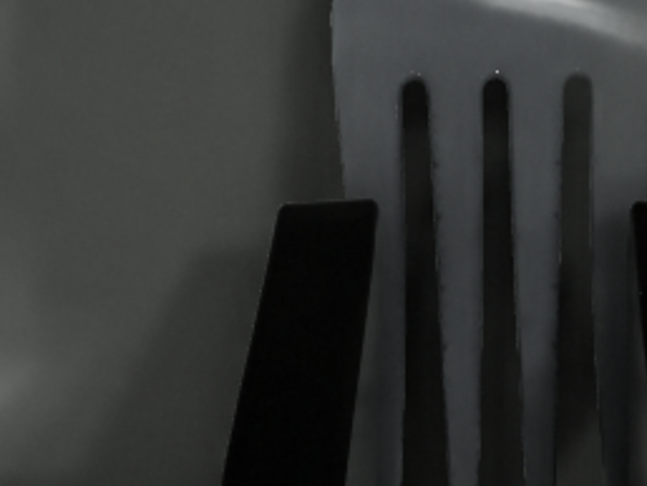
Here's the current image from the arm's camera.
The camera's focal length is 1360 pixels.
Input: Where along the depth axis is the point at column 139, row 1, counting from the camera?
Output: Its depth is about 120 millimetres.
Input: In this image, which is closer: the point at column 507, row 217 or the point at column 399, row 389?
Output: The point at column 399, row 389 is nearer.
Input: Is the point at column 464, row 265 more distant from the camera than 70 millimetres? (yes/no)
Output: yes
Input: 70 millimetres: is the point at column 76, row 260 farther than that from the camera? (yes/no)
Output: yes
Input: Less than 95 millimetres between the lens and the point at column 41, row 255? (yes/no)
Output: no
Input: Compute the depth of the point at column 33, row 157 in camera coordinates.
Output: Roughly 126 millimetres.
